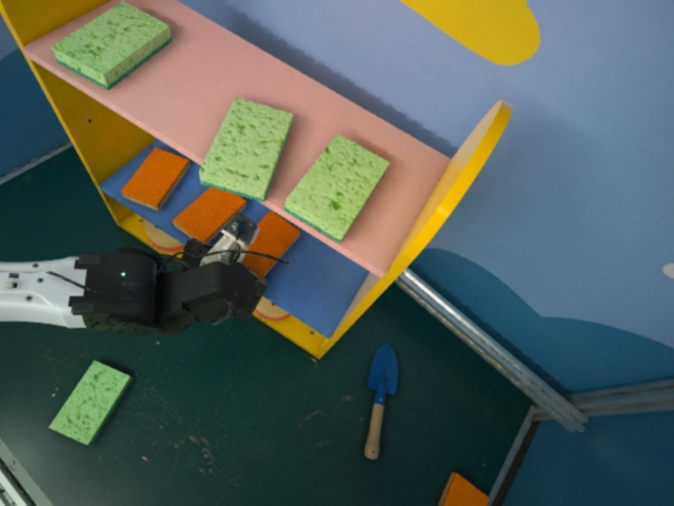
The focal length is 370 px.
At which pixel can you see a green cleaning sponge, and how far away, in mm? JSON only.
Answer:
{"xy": [103, 378], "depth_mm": 612}

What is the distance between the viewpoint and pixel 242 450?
0.633 metres

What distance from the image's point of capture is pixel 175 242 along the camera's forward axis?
720 mm

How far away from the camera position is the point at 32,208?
73.4 centimetres

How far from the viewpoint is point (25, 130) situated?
779mm

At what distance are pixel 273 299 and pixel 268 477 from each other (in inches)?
11.82

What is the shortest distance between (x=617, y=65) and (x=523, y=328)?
475 mm

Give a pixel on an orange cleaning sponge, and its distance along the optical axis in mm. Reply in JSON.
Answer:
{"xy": [163, 171], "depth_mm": 656}

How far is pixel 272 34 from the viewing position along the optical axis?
2.114 feet

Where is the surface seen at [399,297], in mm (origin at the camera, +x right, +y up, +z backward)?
(136, -99, -836)

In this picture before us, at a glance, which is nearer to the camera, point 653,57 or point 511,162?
point 653,57

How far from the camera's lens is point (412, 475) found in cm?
68.0

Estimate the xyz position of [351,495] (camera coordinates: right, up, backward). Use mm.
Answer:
(23, -415, -642)

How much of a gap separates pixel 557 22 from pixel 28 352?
0.894 m

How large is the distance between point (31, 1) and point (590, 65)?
604 mm

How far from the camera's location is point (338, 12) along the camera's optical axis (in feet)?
1.771

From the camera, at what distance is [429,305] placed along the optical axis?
2.443 ft

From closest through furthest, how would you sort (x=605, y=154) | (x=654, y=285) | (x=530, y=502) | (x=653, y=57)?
1. (x=653, y=57)
2. (x=605, y=154)
3. (x=654, y=285)
4. (x=530, y=502)

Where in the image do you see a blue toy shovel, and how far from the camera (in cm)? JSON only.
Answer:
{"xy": [383, 375], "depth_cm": 74.0}

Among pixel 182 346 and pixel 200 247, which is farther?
pixel 182 346
